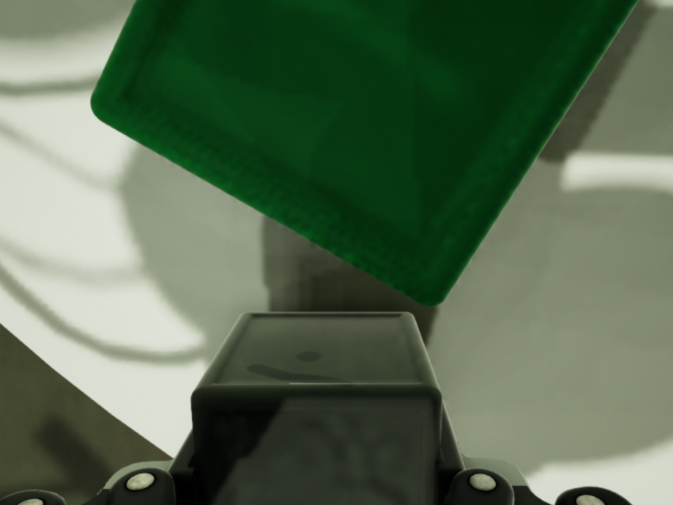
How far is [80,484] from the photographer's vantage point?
1.023 m

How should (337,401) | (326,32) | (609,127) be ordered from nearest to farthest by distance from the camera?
(326,32)
(337,401)
(609,127)

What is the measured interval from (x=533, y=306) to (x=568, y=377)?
0.098 ft

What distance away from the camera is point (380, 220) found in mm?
67

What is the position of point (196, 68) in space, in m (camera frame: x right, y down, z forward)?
(-0.017, -0.022, 0.065)

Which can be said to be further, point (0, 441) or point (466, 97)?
point (0, 441)

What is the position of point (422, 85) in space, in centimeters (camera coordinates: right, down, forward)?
(1.1, -2.0, 6.4)

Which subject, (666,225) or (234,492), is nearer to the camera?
(234,492)

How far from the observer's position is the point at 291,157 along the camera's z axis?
0.218 feet

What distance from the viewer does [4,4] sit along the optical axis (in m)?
0.165

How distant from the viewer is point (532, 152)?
64 mm

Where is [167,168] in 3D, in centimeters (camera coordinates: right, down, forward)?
(-5.5, -2.7, 17.3)

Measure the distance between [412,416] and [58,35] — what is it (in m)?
0.155

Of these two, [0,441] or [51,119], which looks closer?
[51,119]

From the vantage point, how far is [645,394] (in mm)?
181

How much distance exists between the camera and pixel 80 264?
181 mm

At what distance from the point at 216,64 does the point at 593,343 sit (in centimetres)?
16.4

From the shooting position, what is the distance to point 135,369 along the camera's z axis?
7.41 inches

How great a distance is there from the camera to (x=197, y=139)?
6.6 centimetres

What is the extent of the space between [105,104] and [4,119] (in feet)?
0.441

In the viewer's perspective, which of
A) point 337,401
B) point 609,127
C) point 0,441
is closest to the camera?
point 337,401

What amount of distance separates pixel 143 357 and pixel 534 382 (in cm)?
13.8
